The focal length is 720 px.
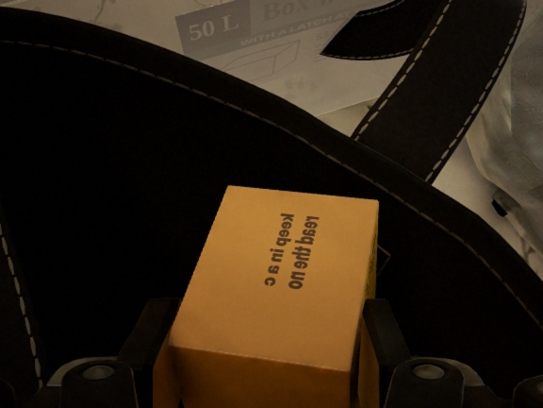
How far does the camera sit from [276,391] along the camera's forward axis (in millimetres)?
146

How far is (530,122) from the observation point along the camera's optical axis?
0.392m

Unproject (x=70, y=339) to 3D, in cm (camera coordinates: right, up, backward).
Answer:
(-9.2, -6.2, -32.9)

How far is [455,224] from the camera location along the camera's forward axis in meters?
0.177

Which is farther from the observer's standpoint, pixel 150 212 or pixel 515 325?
pixel 150 212

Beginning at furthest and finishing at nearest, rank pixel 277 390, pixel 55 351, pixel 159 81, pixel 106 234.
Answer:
pixel 55 351 > pixel 106 234 > pixel 159 81 > pixel 277 390

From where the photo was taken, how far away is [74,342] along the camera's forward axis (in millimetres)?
331

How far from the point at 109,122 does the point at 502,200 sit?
0.338 meters

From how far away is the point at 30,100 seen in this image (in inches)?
8.59

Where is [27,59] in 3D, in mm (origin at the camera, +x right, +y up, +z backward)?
(-69, 41, -204)

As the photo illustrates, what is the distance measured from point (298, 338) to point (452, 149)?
8.9 centimetres

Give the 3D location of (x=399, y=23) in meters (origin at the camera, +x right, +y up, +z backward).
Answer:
(0.061, 0.087, -0.343)

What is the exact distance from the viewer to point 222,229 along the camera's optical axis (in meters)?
0.165

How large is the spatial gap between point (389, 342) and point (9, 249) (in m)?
0.096

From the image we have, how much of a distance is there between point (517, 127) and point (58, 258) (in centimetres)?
25.5

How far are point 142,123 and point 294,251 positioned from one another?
0.082 meters

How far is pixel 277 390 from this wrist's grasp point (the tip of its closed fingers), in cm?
2.1

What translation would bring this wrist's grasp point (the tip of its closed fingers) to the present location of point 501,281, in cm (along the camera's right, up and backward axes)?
(5.8, 1.2, -1.1)

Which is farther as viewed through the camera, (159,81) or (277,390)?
(159,81)

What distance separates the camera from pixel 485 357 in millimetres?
206

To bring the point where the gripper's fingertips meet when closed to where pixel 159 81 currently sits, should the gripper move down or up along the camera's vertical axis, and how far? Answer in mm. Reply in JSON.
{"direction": "up", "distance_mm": 65}

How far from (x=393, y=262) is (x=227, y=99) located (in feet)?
0.222

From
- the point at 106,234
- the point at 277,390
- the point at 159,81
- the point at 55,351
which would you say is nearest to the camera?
the point at 277,390

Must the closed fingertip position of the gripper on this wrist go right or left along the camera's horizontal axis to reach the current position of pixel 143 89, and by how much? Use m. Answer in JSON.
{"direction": "left", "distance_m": 0.036}

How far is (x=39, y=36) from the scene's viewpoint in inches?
7.64

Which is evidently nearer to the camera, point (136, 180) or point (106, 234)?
point (136, 180)

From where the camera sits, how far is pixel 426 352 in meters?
0.233
